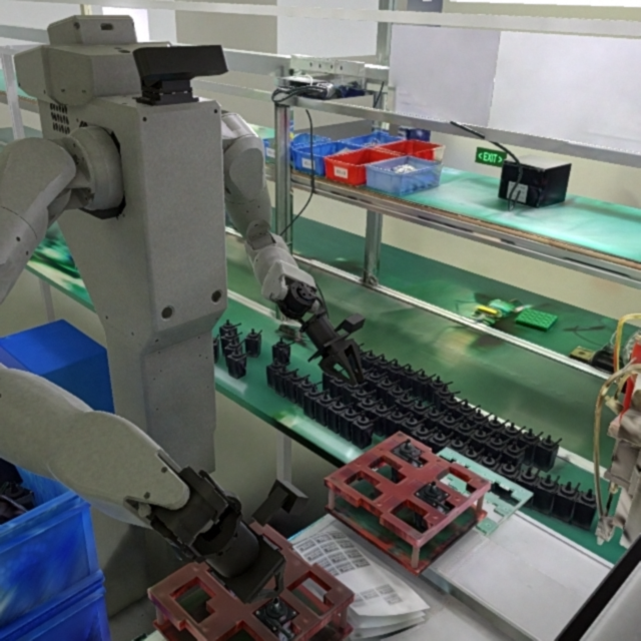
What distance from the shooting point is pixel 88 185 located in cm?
118.5

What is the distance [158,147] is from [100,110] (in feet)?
0.439

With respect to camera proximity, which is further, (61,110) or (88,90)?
(61,110)

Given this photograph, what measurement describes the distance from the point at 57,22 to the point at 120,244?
44.0 centimetres

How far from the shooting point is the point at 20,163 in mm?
1109

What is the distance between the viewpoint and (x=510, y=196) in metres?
1.585

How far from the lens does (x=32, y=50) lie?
1222 millimetres

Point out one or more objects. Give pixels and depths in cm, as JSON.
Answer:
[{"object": "green rectangular block", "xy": [536, 319], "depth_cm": 230.3}, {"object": "red fixture", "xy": [375, 511], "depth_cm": 107.9}, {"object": "red tray", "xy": [356, 176], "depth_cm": 189.3}]

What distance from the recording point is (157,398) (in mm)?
1440

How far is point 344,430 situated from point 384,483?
21.65 inches

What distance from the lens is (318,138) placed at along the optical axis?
2233mm

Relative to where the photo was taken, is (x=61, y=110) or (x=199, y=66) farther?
(x=61, y=110)

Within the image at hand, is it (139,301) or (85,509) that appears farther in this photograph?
(139,301)

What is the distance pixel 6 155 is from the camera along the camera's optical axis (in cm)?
111.0

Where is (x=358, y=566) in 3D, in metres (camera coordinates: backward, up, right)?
(-1.066, -0.392, 0.060)

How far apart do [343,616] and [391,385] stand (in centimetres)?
90.9

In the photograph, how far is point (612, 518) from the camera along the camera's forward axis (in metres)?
1.030

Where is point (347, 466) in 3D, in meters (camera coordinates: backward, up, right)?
(-1.168, -0.255, 0.046)
